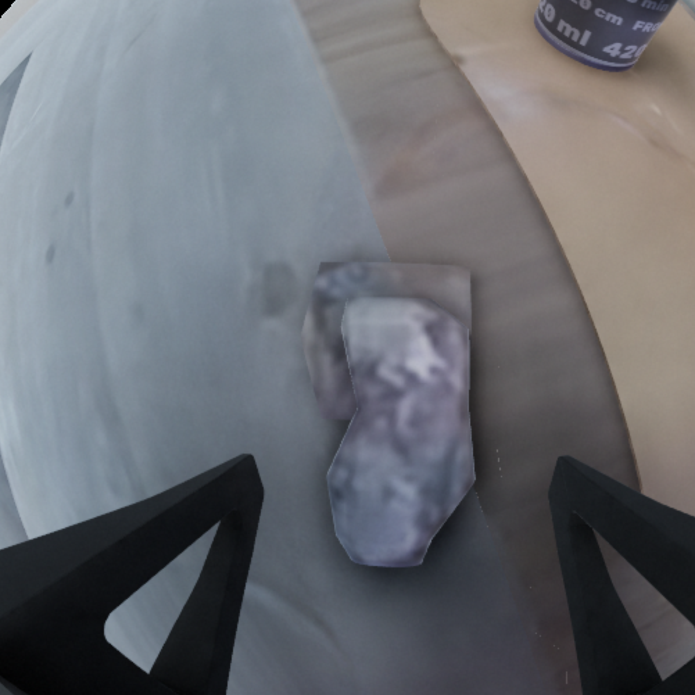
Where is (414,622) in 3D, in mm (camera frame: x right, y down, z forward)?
(24, 119, 130)

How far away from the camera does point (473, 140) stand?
13.9 cm

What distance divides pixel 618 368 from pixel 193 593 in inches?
6.25

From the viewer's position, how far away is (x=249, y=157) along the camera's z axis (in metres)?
0.158

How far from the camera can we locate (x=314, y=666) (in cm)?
13.7

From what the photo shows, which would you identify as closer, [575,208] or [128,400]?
[575,208]

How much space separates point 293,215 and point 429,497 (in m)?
0.121

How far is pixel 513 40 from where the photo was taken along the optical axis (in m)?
0.136

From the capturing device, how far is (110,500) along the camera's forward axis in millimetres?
162

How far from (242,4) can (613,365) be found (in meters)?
0.307

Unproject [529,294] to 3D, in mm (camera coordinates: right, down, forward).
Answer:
(69, -21, 131)

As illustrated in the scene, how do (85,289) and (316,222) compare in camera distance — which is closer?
(316,222)

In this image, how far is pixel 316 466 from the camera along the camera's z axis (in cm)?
14.2

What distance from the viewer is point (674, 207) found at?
11.6cm

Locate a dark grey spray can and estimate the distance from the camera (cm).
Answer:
(605, 20), 9.4 cm

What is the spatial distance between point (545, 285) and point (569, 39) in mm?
136

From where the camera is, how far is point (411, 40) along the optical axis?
14.9cm

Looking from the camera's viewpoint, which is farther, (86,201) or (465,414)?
(86,201)
